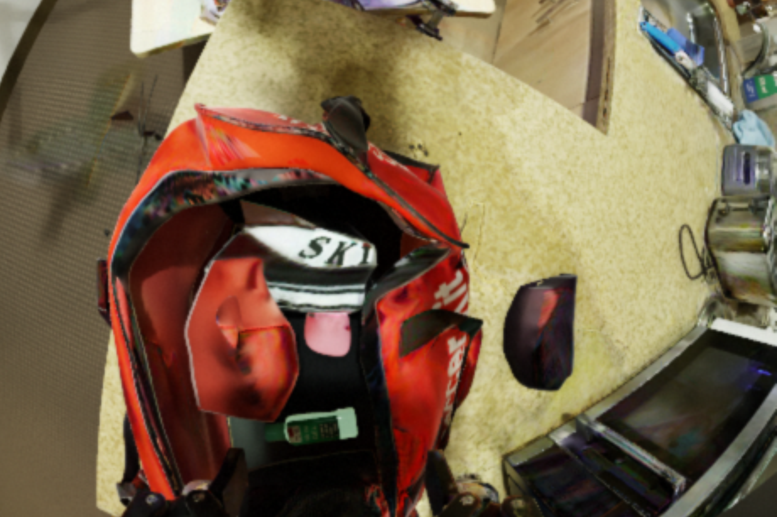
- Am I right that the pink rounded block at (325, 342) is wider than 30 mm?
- yes
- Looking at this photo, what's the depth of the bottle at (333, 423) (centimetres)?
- From the viewpoint of this photo, the bottle at (333, 423) is 42.9 cm away.
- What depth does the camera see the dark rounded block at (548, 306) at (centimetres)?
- The distance between the lens and the dark rounded block at (548, 306) is 41.7 cm.
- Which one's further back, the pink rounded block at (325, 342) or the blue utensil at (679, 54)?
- Of the pink rounded block at (325, 342) and the blue utensil at (679, 54), the camera is farther from the blue utensil.
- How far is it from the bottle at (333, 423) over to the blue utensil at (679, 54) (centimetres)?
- The Euclidean distance from the bottle at (333, 423) to the blue utensil at (679, 54) measures 93.9 cm.
